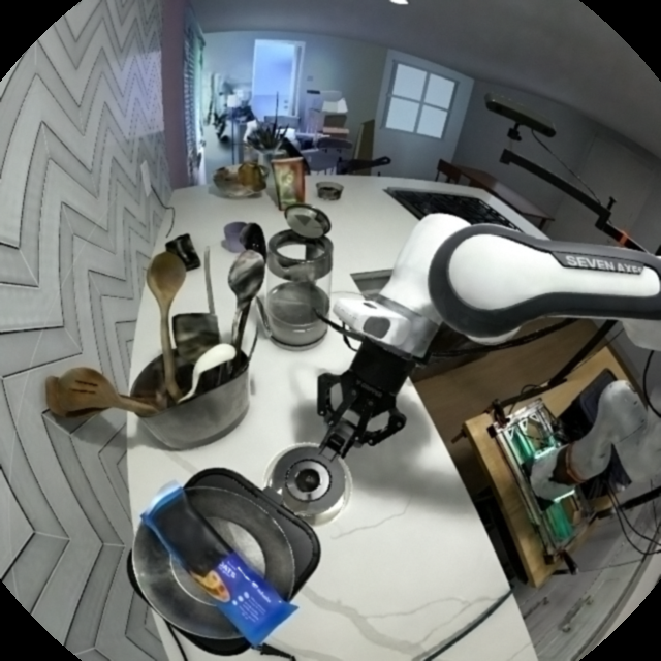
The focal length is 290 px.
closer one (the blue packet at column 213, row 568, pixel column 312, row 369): blue packet at column 213, row 568
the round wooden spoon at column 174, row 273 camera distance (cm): 39.7
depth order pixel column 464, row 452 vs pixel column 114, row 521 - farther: pixel column 464, row 452
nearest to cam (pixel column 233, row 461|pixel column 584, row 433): pixel column 233, row 461
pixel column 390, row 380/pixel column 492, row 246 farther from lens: pixel column 390, row 380
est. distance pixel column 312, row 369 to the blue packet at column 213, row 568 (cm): 48.8
